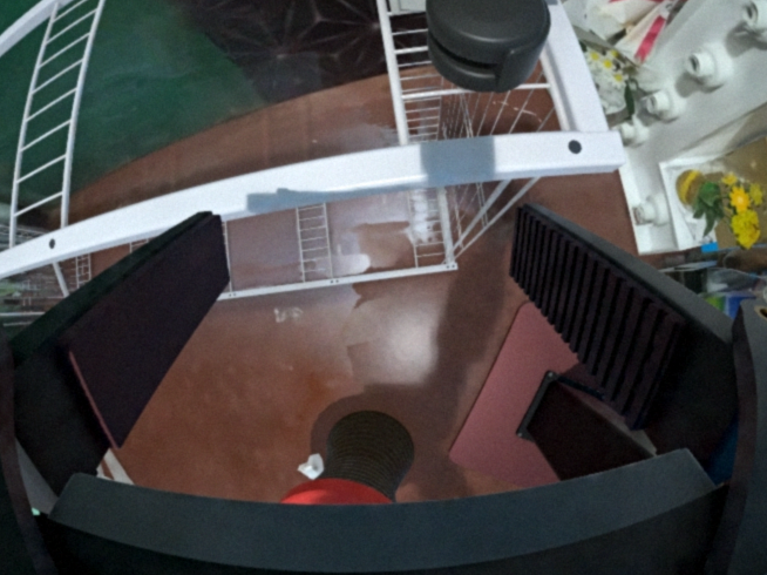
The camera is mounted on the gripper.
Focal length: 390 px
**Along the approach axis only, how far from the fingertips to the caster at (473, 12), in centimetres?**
3.2 cm

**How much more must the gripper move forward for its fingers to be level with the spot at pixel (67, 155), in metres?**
0.104 m

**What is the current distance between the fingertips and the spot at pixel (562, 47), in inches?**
5.4 in

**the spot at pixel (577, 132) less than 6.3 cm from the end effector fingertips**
no

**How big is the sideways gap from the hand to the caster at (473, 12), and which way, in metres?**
right 0.040 m

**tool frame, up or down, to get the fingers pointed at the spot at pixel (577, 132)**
up

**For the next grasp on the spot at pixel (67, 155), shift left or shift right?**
left

